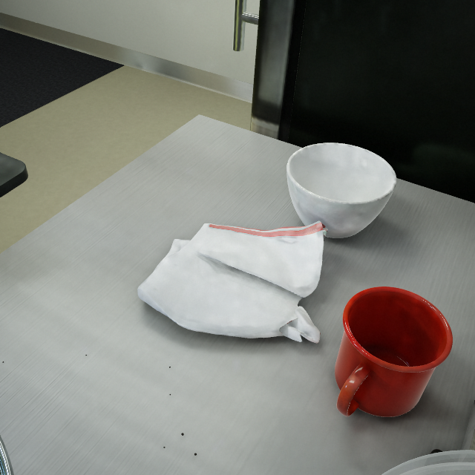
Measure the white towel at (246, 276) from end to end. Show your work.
Actual size ~ 17.2 cm
Opposite edges: (154, 270), (318, 282)
Size in the image = sqrt((318 - 154)**2 + (282 - 270)**2) = 164 px
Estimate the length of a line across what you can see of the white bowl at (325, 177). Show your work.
Actual size ~ 12.6 cm
Opposite edges: (288, 161), (380, 211)
Size in the image = sqrt((380 - 288)**2 + (211 - 161)**2) = 105 px
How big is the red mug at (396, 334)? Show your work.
Actual size ~ 11.2 cm
Opposite edges: (384, 417), (403, 289)
Size in the image = sqrt((403 - 384)**2 + (417 - 289)**2) = 129 px
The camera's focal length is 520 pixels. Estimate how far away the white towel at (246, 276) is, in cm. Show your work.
Depth = focal length * actual size / size in the image = 520 * 17.2 / 164 = 54.5 cm
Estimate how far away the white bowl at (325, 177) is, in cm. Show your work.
Depth = focal length * actual size / size in the image = 520 * 12.6 / 105 = 62.4 cm
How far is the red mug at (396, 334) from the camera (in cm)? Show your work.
Depth = focal length * actual size / size in the image = 520 * 11.2 / 129 = 45.1 cm
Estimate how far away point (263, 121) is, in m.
0.905
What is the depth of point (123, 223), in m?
0.650
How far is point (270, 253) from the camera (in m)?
0.578
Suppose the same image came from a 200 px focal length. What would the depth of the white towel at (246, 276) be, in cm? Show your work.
Depth = focal length * actual size / size in the image = 200 * 17.2 / 164 = 21.0 cm
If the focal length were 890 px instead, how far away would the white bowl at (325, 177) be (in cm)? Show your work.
Depth = focal length * actual size / size in the image = 890 * 12.6 / 105 = 106.8 cm
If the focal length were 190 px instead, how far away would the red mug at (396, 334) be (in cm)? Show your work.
Depth = focal length * actual size / size in the image = 190 * 11.2 / 129 = 16.5 cm
